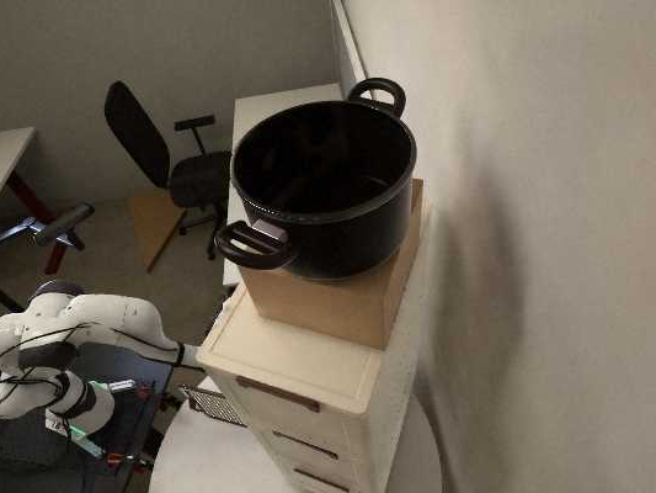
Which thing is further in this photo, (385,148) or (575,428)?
(385,148)

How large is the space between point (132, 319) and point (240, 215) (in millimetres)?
1227

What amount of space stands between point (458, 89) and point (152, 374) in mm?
1391

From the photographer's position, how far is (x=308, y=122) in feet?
2.21

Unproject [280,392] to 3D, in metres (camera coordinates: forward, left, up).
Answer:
(0.659, 0.073, -0.223)

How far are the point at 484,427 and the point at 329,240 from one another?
0.61m

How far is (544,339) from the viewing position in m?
0.55

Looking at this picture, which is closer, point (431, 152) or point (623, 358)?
point (623, 358)

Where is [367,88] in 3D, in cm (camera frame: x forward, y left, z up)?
(67.6, -6.2, 24.8)

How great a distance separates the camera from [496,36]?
54.9 cm

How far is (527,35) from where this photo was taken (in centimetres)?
47.4

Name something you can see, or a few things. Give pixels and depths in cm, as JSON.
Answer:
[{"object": "white storage cabinet", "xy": [342, 454], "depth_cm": 83.1}, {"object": "black pot", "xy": [297, 199], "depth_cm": 71.3}]

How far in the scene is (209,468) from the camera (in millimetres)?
1377

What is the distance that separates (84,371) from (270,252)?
1.45m

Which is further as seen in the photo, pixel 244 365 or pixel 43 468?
pixel 43 468

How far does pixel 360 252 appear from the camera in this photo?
1.821 feet

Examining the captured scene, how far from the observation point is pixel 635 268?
1.178 ft

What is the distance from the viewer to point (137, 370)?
1570 millimetres
